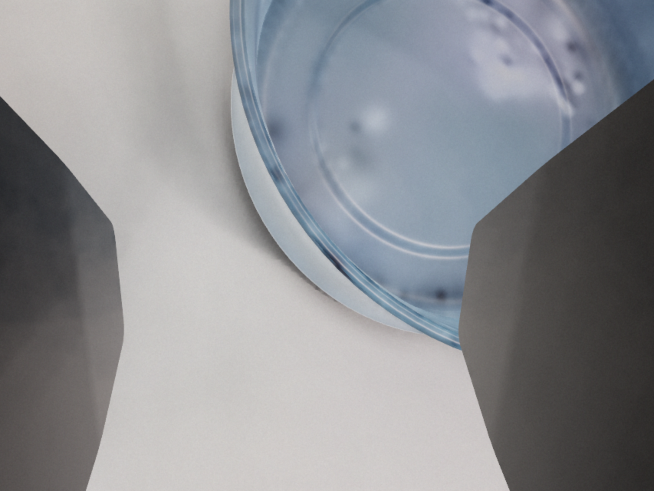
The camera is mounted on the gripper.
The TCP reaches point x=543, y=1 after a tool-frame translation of 6.4 cm right, 1.6 cm down and 14.4 cm forward.
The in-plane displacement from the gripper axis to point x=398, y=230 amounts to 2.7 cm right and 5.5 cm down.
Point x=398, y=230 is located 12.0 cm from the end effector's fingertips.
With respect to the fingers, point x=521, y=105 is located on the right.
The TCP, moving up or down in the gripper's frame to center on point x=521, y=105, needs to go 3.5 cm down.
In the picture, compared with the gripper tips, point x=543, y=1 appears higher.
